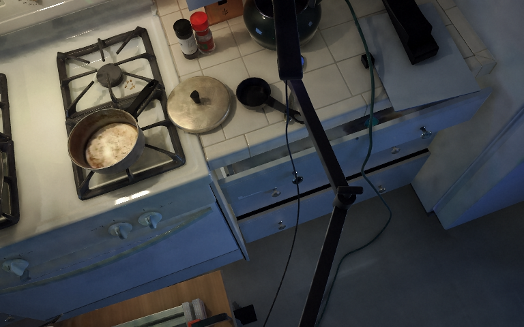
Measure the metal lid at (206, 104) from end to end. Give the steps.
Actual size ≈ 16.0 cm
Endpoints: (167, 104), (231, 104)
Apparent size = 231 - 167 = 64 px
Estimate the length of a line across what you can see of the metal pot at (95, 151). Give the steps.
Actual size ≈ 14.3 cm
Endpoints: (108, 108), (136, 160)
Apparent size = √((136 - 108)² + (160 - 108)²) = 59 px
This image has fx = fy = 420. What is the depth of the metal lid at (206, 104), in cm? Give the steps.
Distance = focal length · actual size / apparent size = 420 · 16.0 / 64 = 105.0 cm
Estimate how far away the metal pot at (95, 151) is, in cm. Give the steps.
Distance = focal length · actual size / apparent size = 420 · 14.3 / 59 = 101.8 cm
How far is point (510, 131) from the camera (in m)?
1.123
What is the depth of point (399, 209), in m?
1.861
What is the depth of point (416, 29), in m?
1.048
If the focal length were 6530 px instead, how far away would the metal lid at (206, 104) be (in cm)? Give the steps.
Distance = focal length · actual size / apparent size = 6530 · 16.0 / 64 = 1632.5 cm
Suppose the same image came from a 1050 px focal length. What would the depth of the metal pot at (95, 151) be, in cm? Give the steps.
Distance = focal length · actual size / apparent size = 1050 · 14.3 / 59 = 254.5 cm
